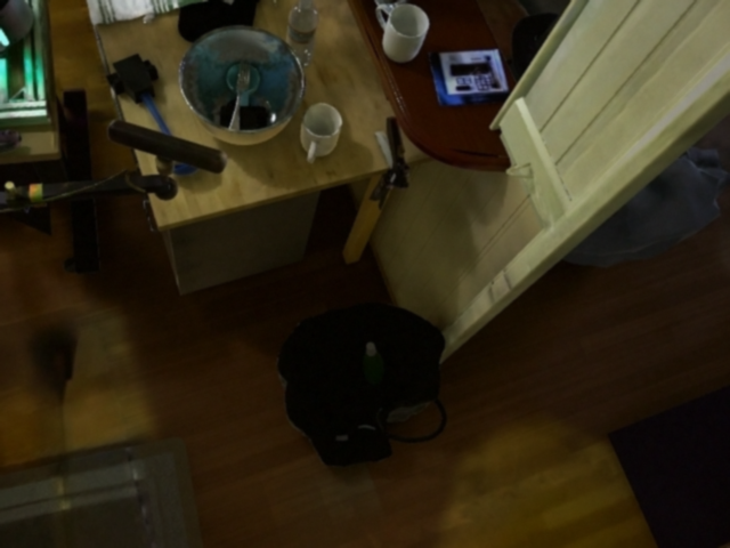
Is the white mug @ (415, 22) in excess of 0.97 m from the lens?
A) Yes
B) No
A) Yes
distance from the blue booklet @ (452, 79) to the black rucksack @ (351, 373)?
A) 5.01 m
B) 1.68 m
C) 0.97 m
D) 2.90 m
C) 0.97 m
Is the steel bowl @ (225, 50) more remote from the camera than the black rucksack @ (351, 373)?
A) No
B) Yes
A) No
